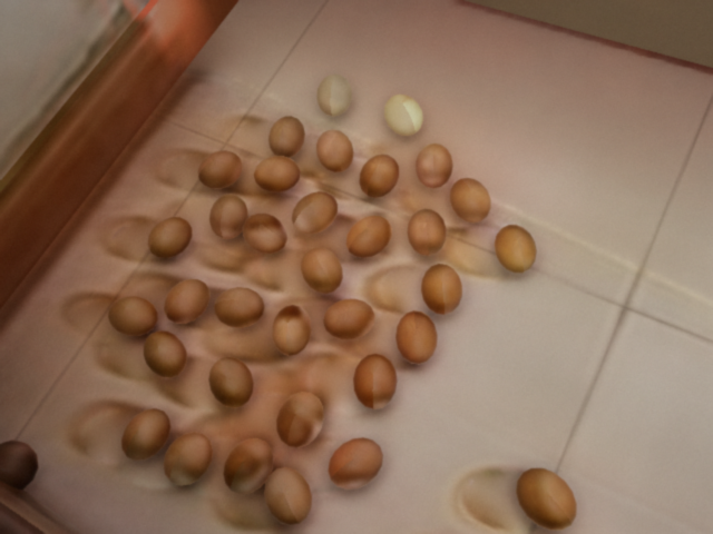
Distance of the brown egg at (382, 383) from camera < 97 cm? Reply YES or NO. YES
Distance of the spot at pixel (518, 378) from camera < 200 cm? Reply YES or NO. YES
Distance of the spot at pixel (148, 373) from camera < 150 cm? Reply YES or NO. YES
Distance of the spot at pixel (246, 335) from camera < 100 cm? Reply YES or NO. YES
Distance of the spot at pixel (150, 367) from camera < 160 cm? Reply YES or NO. YES
Distance of the spot at pixel (171, 91) from camera < 70 cm? Reply YES or NO. NO
The spot at pixel (165, 165) is how far from the camera in centimeters? No need to be exact. Answer in a sentence. The spot at pixel (165, 165) is at a depth of 87 cm.
